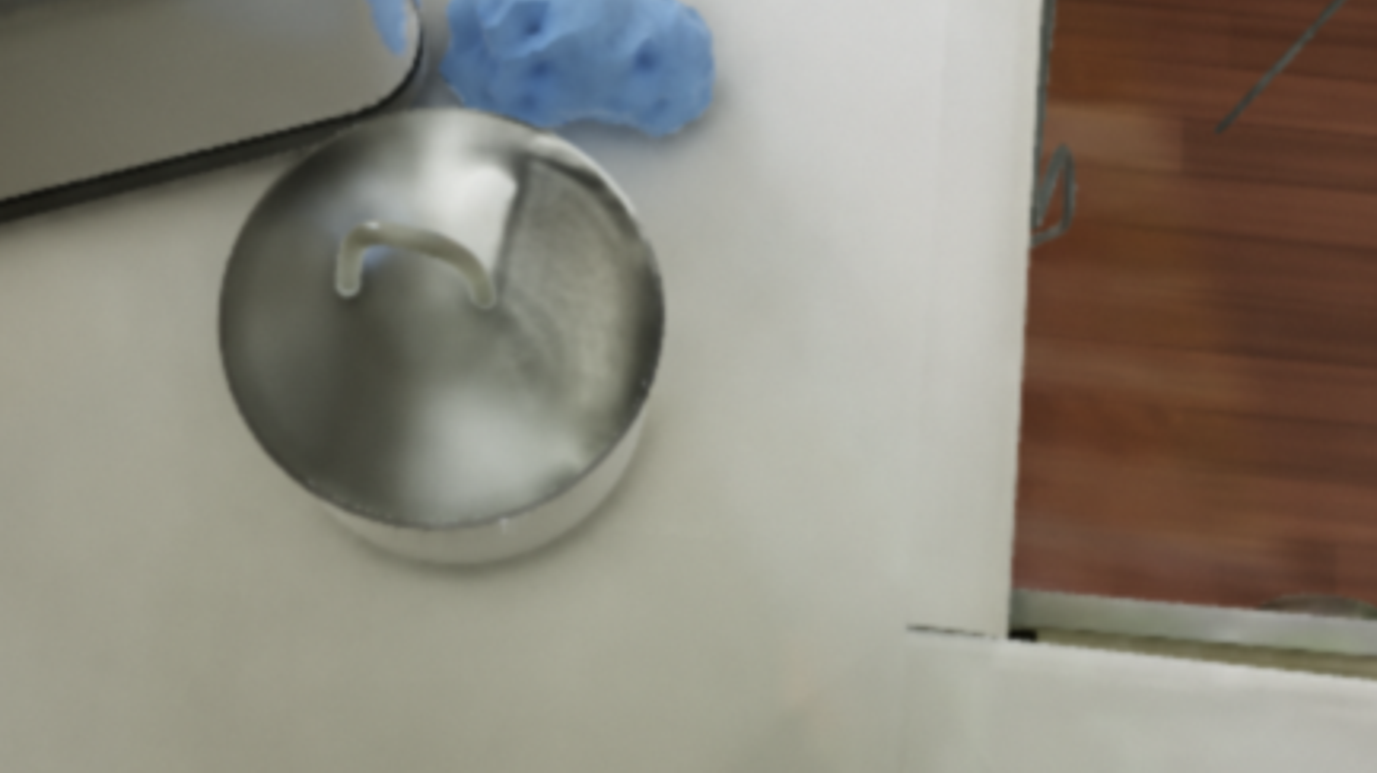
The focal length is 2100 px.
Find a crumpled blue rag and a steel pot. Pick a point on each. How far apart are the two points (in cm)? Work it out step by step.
Crumpled blue rag: pixel (602, 55), depth ≈ 91.6 cm
Steel pot: pixel (427, 545), depth ≈ 87.5 cm
Offset in the image plane ≈ 22.3 cm
Depth offset = 91.6 − 87.5 = 4.1 cm
Straight-line distance = √(offset in the image plane² + depth offset²) = √(22.3² + 4.1²) = 22.7 cm
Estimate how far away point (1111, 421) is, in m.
1.907
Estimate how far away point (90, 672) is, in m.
0.901
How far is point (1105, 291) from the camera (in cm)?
193.7
